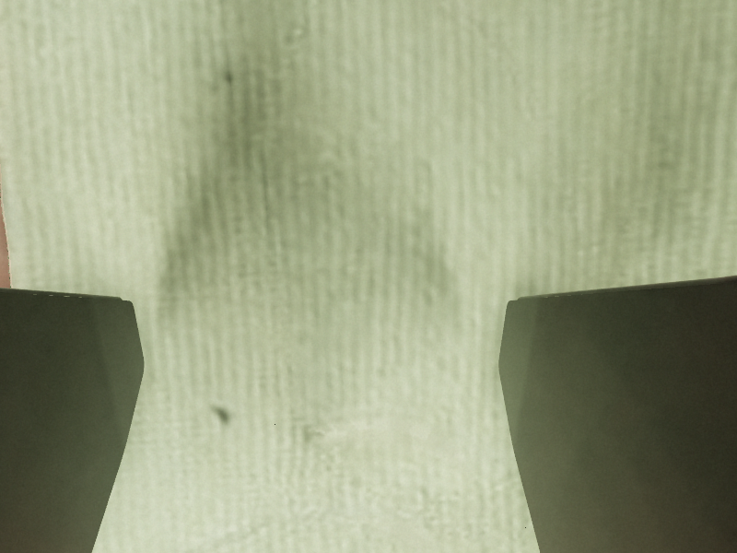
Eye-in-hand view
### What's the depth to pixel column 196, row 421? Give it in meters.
0.129 meters

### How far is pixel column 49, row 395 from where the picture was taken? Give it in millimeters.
83 millimeters

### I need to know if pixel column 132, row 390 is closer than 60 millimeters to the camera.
no

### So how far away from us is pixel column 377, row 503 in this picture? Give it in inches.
5.2 inches

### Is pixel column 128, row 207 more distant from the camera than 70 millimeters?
yes

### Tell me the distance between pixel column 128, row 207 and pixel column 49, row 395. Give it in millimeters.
43 millimeters

